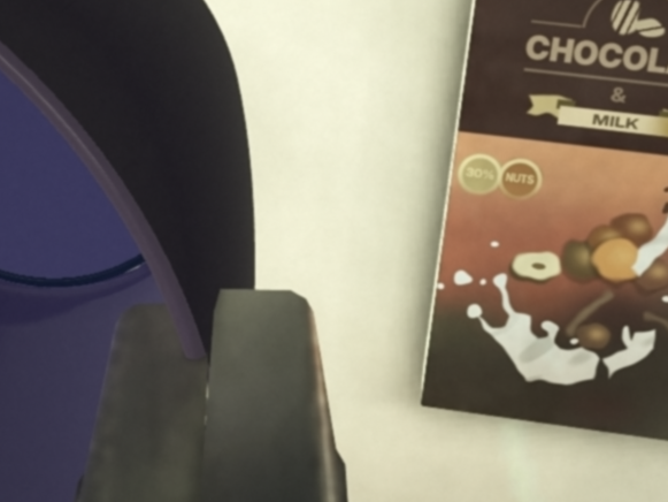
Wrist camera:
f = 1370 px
(1) Need depth of pixel (412, 195) from the camera. Use cm.
Solution: 22.9 centimeters
(2) quick q: the small brown food box located at (638, 139) under 12 centimeters from the cam?
Solution: no
(3) What's the camera's distance to pixel (265, 157), in cm?
Solution: 22.9 centimeters
(4) Need depth of pixel (439, 170) from the camera. Use cm.
Solution: 22.7 centimeters
(5) How far away does pixel (511, 324) sit from the point where this was shot, in cm?
Solution: 21.7 centimeters
(6) Tell me how far into the scene pixel (305, 139) sits, measured from the camera. Use cm.
Solution: 22.7 centimeters
(7) Say how far pixel (439, 170) is from the small brown food box located at (638, 139). Use cm.
Solution: 3.5 centimeters
(8) So is pixel (411, 322) further from the camera than 10 centimeters, would you say?
Solution: yes
